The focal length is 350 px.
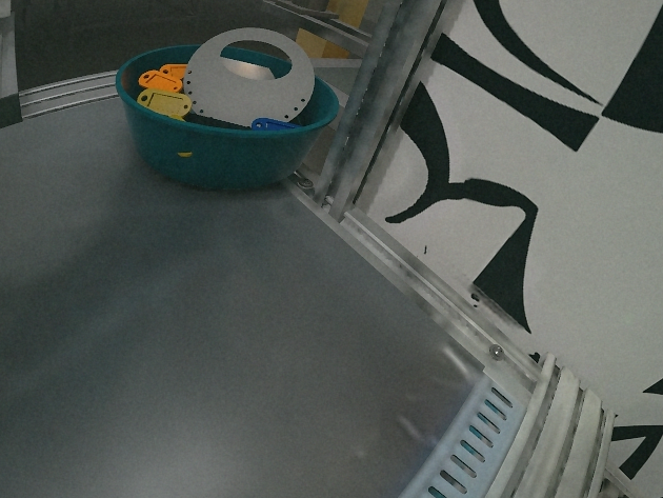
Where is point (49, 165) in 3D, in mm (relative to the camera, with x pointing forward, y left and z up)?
(197, 207, 57)

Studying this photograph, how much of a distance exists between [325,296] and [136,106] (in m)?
0.161

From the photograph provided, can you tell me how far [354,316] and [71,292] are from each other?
0.157 m

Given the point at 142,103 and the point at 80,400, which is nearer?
the point at 80,400

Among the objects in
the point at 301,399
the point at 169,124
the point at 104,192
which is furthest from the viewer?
the point at 104,192

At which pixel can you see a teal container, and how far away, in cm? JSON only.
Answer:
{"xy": [250, 168], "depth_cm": 22.2}

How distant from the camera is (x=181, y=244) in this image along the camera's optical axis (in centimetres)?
19.4

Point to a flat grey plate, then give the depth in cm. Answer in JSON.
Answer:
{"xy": [280, 99], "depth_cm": 25.5}

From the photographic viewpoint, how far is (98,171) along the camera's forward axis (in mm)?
211

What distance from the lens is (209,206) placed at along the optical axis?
0.223 m

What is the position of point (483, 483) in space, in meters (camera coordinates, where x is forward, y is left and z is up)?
(0.144, -0.078, -0.123)

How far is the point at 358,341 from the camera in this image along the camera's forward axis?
18.7cm

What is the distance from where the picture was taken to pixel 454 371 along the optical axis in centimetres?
19.1

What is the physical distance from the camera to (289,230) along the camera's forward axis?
23.1 centimetres

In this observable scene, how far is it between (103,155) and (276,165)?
136 millimetres

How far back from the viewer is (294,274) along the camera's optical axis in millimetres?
207

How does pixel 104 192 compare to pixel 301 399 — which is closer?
pixel 301 399

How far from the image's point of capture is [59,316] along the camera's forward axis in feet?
0.451

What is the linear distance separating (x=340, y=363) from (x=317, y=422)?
35 mm
